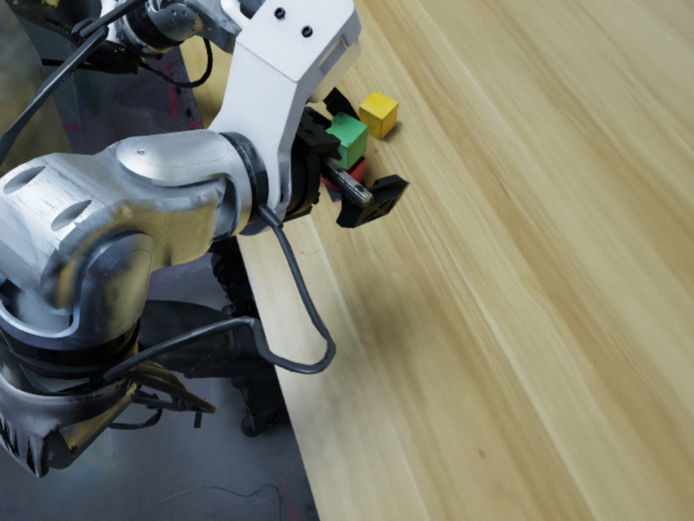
- Pick the nearer of the surface at 115,307 and the yellow block at 372,116.
- The surface at 115,307, it seems.
- distance the surface at 633,92 and the surface at 228,508
- It's about 1186 millimeters.
- Tell me the distance from the viewpoint to the surface at 242,513.
- Roughly 1057 millimeters.
